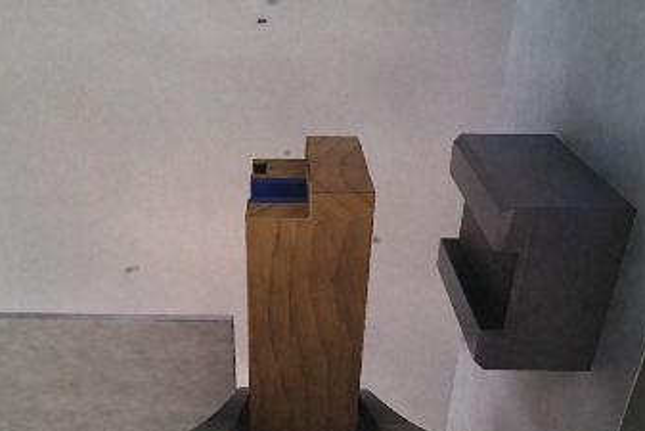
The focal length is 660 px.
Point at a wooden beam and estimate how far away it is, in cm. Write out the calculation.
Position in the image: (303, 265)
Opposite edges: (247, 309), (365, 309)
Apparent span = 365 - 247 = 118 px
Actual span ≈ 2.6 cm
Distance from the camera = focal length · actual span / apparent span = 660 · 2.6 / 118 = 14.5 cm
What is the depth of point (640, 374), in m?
0.123
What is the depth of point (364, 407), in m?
0.169
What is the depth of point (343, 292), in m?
0.142
